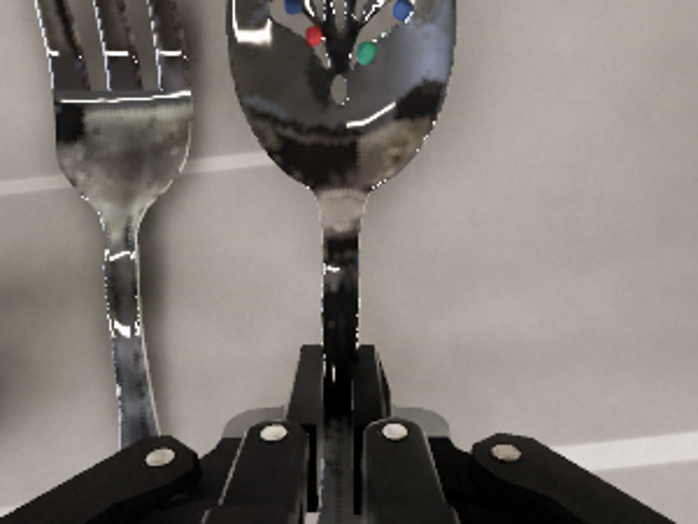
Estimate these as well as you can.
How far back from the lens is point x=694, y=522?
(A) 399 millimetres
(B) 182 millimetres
B
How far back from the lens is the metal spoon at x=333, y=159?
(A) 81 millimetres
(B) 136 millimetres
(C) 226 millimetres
B
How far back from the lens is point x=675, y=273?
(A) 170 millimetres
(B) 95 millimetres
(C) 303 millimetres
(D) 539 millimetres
A
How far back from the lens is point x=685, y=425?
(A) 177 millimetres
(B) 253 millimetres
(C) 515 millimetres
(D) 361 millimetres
A
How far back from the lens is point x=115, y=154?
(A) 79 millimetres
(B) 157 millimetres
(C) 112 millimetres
B
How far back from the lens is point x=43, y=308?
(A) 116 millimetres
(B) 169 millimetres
B
